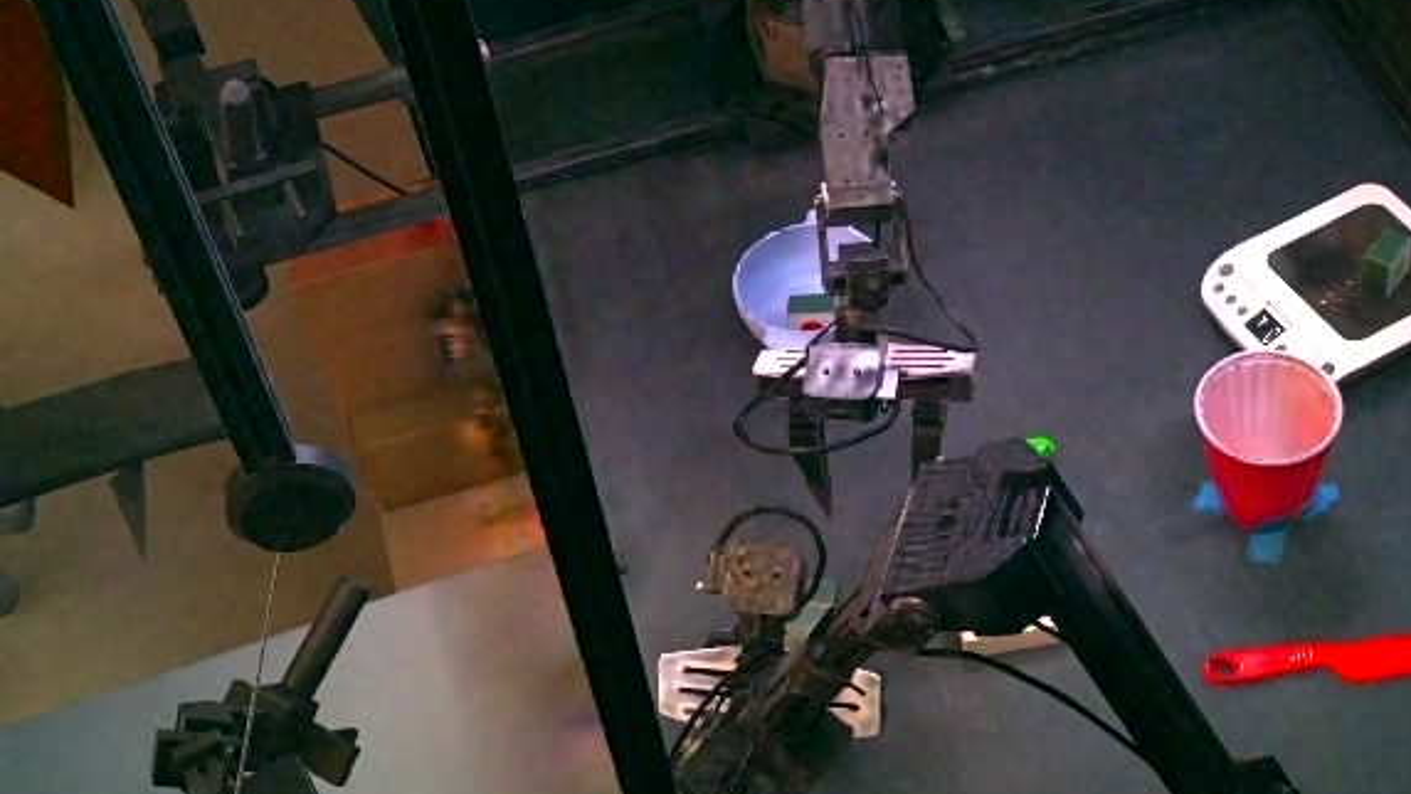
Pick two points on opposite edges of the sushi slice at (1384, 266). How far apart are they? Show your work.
True size ~ 5.0 cm
Edges: (1371, 293), (1401, 233)
Size in the image = sqrt((1401 - 1371)**2 + (293 - 233)**2) = 67 px
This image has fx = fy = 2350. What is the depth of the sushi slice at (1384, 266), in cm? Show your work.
Depth = focal length * true size / size in the image = 2350 * 5.0 / 67 = 175.4 cm
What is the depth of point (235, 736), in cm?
140.8
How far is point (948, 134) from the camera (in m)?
2.003
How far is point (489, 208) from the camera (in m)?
0.651
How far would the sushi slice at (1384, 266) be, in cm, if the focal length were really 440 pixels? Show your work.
Depth = focal length * true size / size in the image = 440 * 5.0 / 67 = 32.8 cm
